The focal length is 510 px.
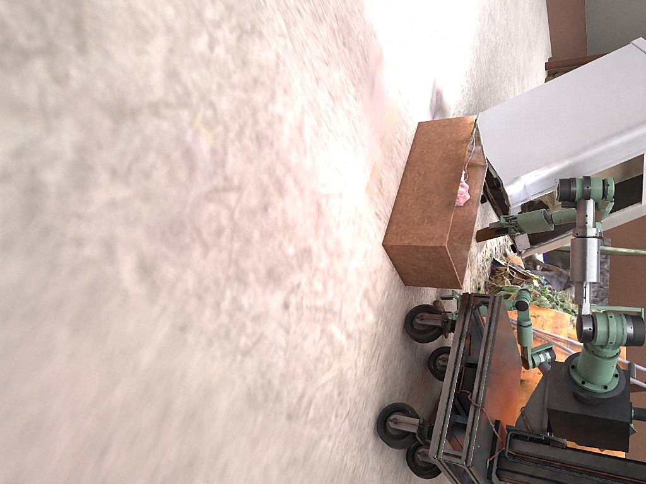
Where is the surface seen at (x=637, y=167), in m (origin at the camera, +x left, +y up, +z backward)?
(-1.440, 0.342, -2.314)

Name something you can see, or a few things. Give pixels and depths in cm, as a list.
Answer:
- brown wooden box (441, 253): 167.2 cm

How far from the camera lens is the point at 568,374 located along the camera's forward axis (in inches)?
59.71

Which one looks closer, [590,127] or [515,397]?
[515,397]

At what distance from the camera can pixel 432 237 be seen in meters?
1.674

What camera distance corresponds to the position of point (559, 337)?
8.359 feet

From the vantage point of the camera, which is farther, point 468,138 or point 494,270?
point 494,270

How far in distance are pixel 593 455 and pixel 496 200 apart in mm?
1619

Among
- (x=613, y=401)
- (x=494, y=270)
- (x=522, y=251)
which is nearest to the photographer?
(x=613, y=401)

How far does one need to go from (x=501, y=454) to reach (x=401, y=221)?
32.63 inches

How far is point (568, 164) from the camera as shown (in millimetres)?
2119

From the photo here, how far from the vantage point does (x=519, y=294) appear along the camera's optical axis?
6.860 feet

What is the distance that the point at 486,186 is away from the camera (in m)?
2.891

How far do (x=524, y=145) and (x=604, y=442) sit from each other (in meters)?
1.252

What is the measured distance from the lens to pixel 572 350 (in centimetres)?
244.2

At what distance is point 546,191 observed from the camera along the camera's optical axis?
2.206 metres

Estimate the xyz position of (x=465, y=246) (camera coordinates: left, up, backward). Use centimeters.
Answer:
(-54.1, -1.8, -191.4)

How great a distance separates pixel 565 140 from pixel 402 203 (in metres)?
0.905
